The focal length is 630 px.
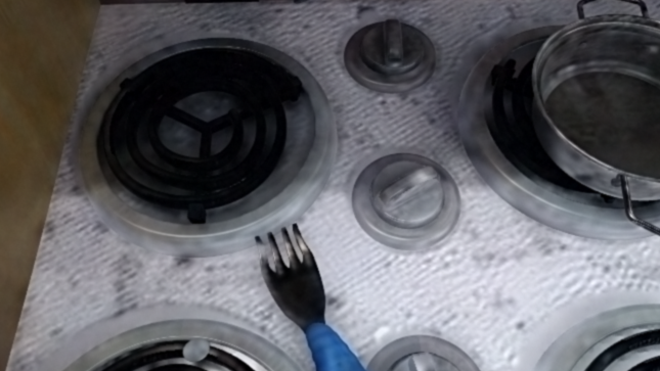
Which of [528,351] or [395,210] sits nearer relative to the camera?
[528,351]

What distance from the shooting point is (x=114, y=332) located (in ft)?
0.938

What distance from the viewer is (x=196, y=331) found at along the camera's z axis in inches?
10.79

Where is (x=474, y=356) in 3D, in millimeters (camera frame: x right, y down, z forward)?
(62, 73, 278)

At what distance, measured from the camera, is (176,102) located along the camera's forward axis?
1.109 ft

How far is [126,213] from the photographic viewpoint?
302 millimetres

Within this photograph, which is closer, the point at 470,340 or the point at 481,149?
the point at 470,340

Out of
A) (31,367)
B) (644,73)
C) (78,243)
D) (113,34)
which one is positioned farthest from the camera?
(113,34)

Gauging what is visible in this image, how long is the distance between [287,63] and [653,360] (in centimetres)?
22.5

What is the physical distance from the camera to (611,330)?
27.1 cm

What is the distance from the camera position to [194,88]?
0.337 metres

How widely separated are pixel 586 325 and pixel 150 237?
0.647ft

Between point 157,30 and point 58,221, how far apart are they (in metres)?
0.133

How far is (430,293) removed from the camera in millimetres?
293

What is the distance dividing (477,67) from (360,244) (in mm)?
122

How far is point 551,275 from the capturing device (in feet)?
0.973

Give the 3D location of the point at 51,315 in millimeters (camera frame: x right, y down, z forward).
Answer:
(-126, 58, 291)
